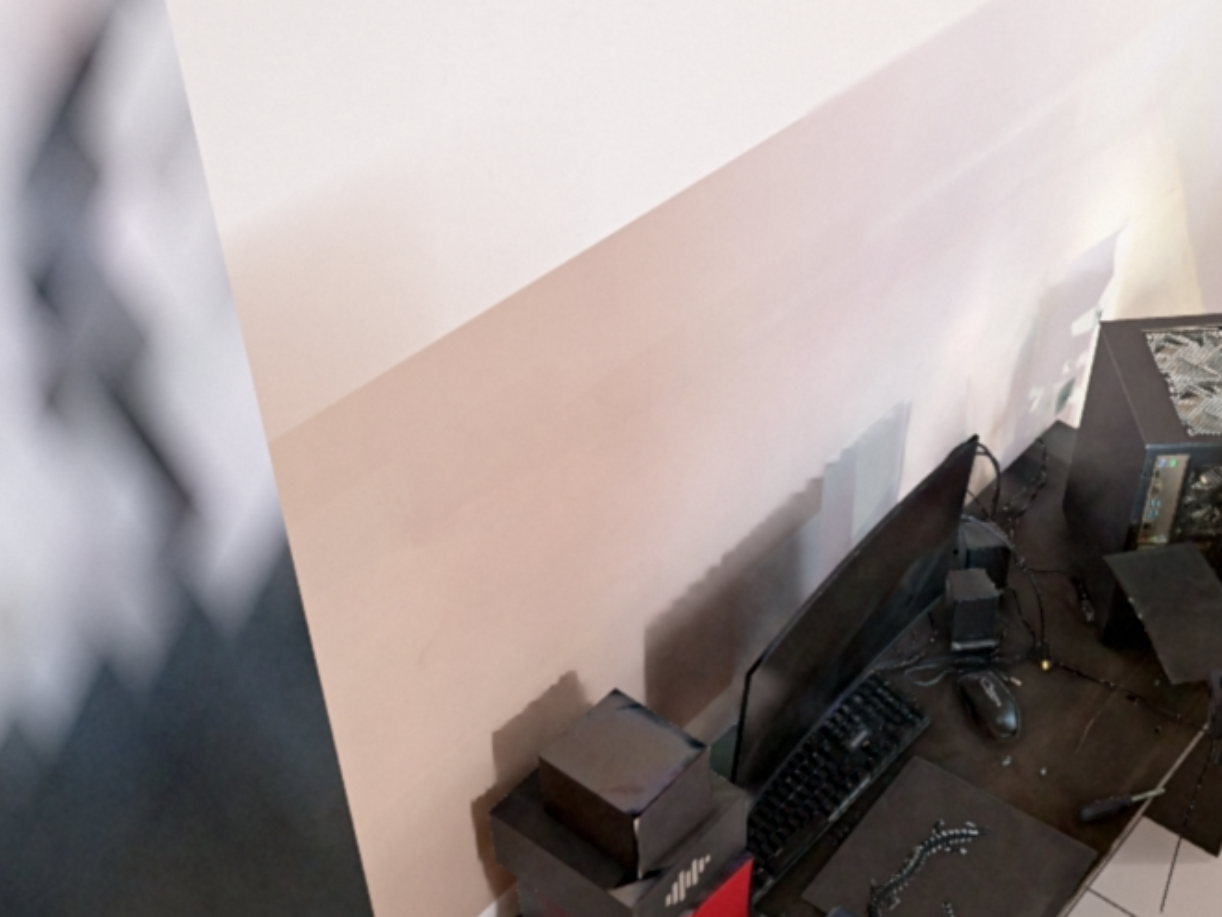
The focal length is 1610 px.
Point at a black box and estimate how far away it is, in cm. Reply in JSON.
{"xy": [637, 788], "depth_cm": 169.9}
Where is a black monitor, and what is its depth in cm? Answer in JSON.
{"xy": [822, 667], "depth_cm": 205.6}
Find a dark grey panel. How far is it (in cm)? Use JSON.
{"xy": [1159, 590], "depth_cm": 207.1}
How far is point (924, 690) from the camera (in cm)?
233.2
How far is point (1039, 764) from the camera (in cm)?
222.6
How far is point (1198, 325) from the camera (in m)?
2.360
